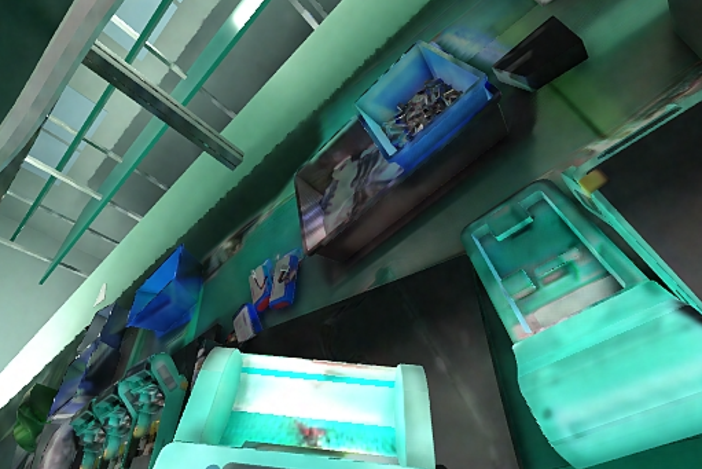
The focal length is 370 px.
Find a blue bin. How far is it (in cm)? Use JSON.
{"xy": [180, 282], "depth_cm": 63.8}
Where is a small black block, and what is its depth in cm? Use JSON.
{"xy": [544, 66], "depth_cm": 33.1}
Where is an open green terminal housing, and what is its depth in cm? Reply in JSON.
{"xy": [120, 417], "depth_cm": 56.3}
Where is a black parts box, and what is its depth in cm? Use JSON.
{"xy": [488, 124], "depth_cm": 32.9}
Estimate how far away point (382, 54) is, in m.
0.627
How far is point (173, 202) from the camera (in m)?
1.196
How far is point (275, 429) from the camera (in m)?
0.130
